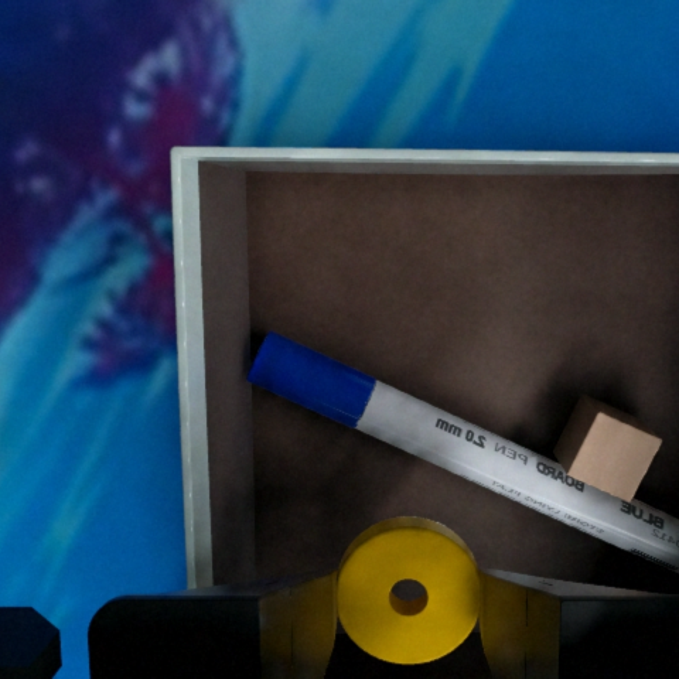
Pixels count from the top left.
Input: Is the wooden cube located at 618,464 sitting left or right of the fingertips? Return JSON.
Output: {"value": "right"}
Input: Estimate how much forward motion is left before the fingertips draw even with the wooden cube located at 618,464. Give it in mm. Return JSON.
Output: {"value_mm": 18}
